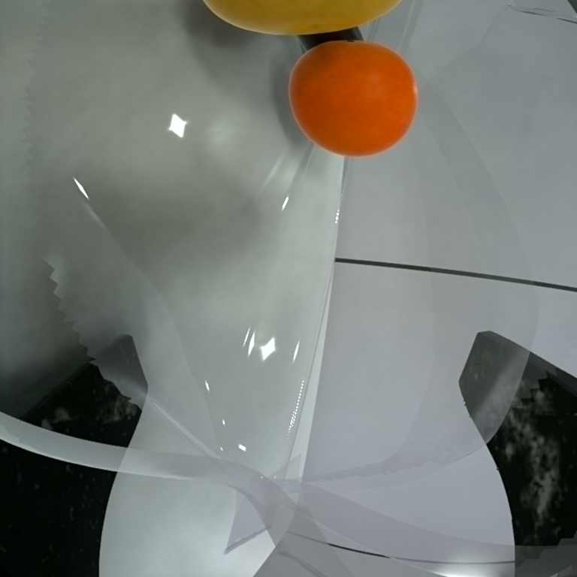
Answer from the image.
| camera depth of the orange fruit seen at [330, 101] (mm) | 117 |
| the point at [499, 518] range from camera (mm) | 207 |
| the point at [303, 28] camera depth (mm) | 71 |
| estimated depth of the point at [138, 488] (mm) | 84 |
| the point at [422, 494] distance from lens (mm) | 256 |
